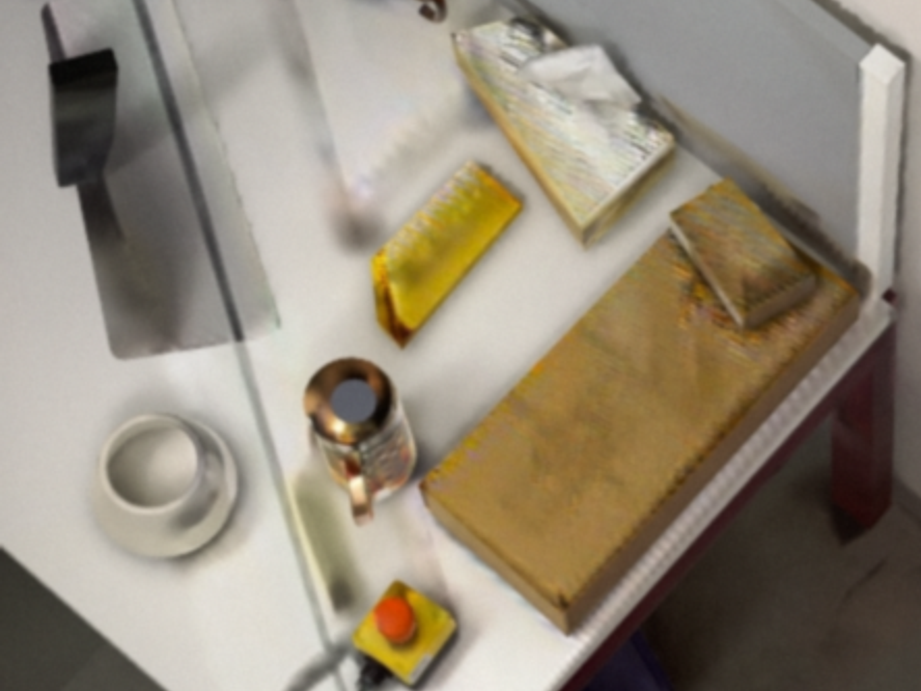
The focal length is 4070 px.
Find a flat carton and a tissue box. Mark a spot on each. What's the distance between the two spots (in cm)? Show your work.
Flat carton: at (633, 411), depth ≈ 396.5 cm
Tissue box: at (604, 162), depth ≈ 406.2 cm
Difference across the image ≈ 24.8 cm
Depth difference = 406.2 - 396.5 = 9.7 cm
Straight-line distance = √(difference across the image² + depth difference²) = √(24.8² + 9.7²) = 26.6 cm
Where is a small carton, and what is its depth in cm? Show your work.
Pixel: (745, 260)
Edge pixels: (701, 194), (783, 310)
Apparent size = √((783 - 701)² + (310 - 194)²) = 142 px
Physical size ≈ 14.0 cm
Distance from the camera = focal length × physical size / apparent size = 4070 × 14.0 / 142 = 401.3 cm
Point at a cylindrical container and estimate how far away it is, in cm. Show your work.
Pixel: (380, 463)
Edge pixels: (329, 472), (410, 430)
Apparent size = √((410 - 329)² + (472 - 430)²) = 91 px
Physical size ≈ 9.0 cm
Distance from the camera = focal length × physical size / apparent size = 4070 × 9.0 / 91 = 402.5 cm
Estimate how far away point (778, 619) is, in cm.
473.9
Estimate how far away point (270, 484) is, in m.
4.039
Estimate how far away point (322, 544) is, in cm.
401.5
